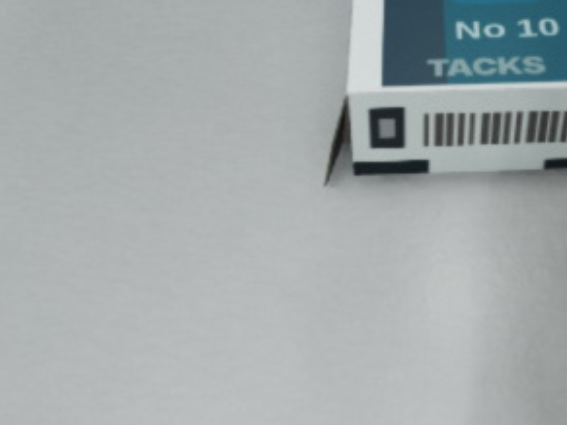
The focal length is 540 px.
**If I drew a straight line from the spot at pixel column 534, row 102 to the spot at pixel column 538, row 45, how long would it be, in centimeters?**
About 1.5 cm

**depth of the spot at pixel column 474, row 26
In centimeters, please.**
About 12.0 cm

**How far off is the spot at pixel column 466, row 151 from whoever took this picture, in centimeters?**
About 12.2 cm

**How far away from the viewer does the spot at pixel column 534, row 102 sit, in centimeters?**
About 11.1 cm

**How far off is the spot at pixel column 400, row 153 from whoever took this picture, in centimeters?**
About 12.6 cm

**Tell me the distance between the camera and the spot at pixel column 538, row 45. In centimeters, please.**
About 11.4 cm

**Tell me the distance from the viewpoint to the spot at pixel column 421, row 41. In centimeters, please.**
About 12.1 cm

